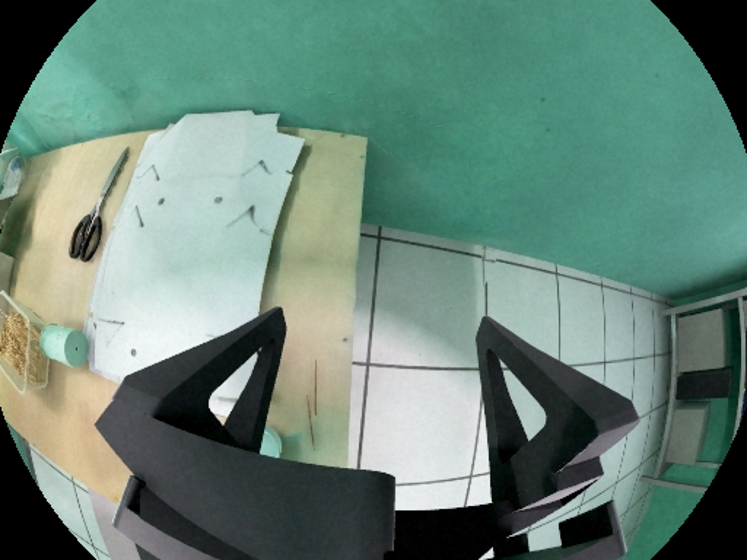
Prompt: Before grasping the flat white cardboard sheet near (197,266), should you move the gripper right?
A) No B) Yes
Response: A

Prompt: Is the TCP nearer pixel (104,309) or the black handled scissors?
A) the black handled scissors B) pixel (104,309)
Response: B

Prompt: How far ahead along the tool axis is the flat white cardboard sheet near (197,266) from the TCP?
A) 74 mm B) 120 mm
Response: B

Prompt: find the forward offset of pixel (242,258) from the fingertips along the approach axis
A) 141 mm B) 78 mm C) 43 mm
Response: A

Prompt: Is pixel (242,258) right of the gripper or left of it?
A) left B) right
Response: A

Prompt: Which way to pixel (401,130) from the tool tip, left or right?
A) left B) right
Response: B

